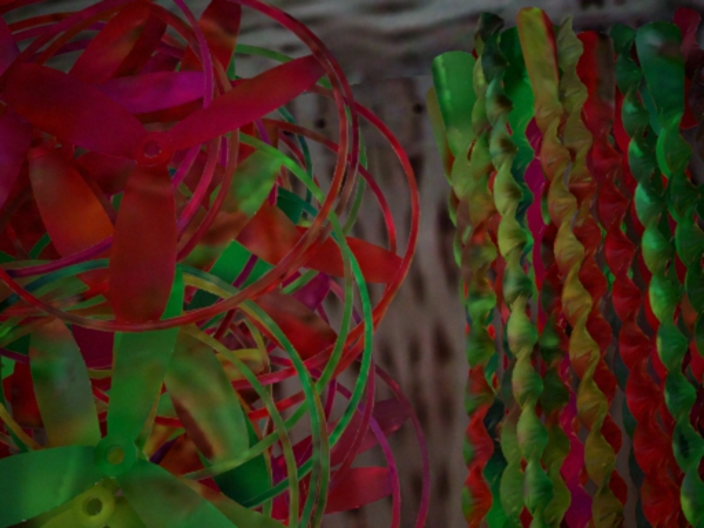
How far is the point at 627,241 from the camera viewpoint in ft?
2.06

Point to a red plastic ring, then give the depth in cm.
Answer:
(58, 117), 58.0 cm

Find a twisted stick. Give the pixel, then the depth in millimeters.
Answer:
(509, 230), 623 millimeters

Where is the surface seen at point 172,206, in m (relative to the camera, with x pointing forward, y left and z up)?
(0.560, 0.057, 0.018)

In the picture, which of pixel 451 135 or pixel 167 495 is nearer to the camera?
pixel 167 495

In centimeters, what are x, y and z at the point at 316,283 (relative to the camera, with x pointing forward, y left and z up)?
(63.9, 1.3, -0.7)

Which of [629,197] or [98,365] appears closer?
[98,365]

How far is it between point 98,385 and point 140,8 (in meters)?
0.13

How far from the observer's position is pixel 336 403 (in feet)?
2.11

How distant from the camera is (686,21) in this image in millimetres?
668

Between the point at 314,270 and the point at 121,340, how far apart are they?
87mm

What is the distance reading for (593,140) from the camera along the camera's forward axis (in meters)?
0.65

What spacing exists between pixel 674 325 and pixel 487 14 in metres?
0.14

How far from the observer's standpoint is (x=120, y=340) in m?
0.56

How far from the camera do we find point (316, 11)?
68.4 centimetres

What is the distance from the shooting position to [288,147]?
27.52 inches

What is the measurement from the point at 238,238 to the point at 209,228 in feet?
0.03

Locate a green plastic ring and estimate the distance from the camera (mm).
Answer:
(140, 480), 535 mm

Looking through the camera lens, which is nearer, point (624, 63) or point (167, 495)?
point (167, 495)

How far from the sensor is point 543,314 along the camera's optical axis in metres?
0.63
